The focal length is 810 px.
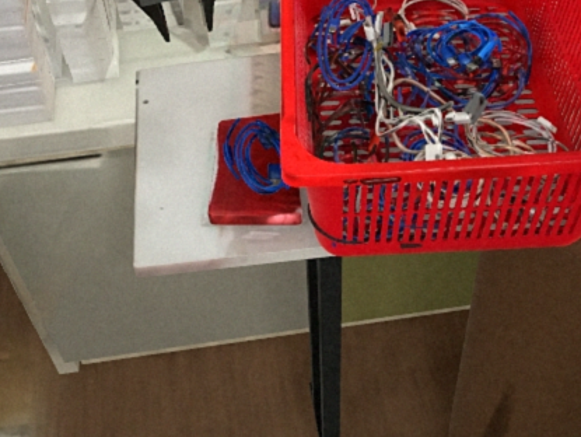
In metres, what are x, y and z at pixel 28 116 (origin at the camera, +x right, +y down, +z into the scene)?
(-0.337, -0.131, 1.030)

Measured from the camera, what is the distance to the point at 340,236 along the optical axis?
682 mm

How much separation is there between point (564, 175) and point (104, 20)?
65.0 centimetres

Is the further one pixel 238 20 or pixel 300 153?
pixel 238 20

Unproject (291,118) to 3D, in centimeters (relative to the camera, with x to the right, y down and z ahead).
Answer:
(0.1, -7.9, 63.5)

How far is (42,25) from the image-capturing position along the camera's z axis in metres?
1.031

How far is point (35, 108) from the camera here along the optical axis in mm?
1022

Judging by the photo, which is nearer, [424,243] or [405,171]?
[405,171]

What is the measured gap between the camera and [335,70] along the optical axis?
2.848 ft

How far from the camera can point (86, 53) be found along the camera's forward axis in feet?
3.450

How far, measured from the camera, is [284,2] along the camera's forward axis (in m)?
0.736

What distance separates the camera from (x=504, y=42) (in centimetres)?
87.9

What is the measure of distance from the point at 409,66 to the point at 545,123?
0.483 feet

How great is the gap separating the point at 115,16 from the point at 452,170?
73.7 centimetres

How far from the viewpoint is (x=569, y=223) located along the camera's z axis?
2.218ft

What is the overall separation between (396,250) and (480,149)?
0.407ft

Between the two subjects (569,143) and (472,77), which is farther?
(472,77)

